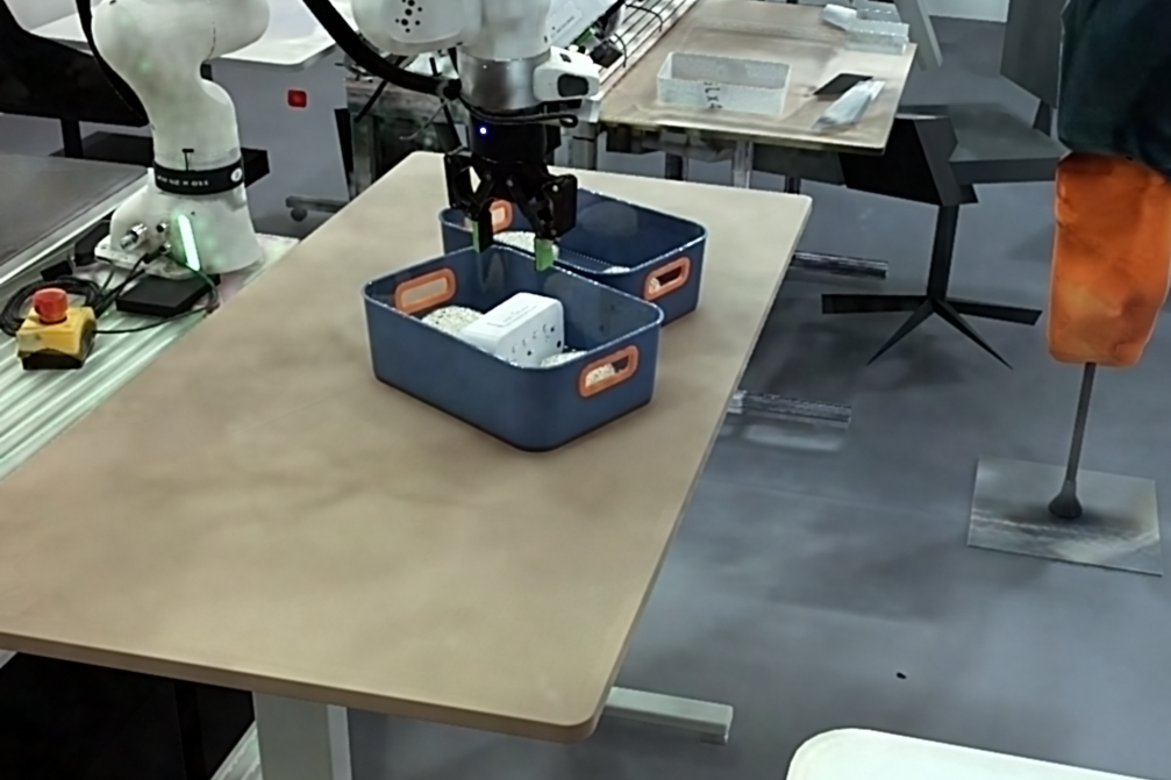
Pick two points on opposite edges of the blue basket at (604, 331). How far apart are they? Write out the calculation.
Physical size ≈ 32.2 cm
Edge pixels: (361, 289), (649, 401)
Size in pixels = sqrt((649 - 361)^2 + (401 - 289)^2) = 309 px
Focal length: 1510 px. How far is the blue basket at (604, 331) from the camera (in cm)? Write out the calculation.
Distance from the camera = focal length * physical size / size in pixels = 1510 * 32.2 / 309 = 157.4 cm
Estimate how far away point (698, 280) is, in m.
1.76
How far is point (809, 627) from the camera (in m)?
2.74
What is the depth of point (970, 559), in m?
2.97
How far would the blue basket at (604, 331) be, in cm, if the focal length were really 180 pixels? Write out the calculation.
Distance from the camera = focal length * physical size / size in pixels = 180 * 32.2 / 309 = 18.8 cm
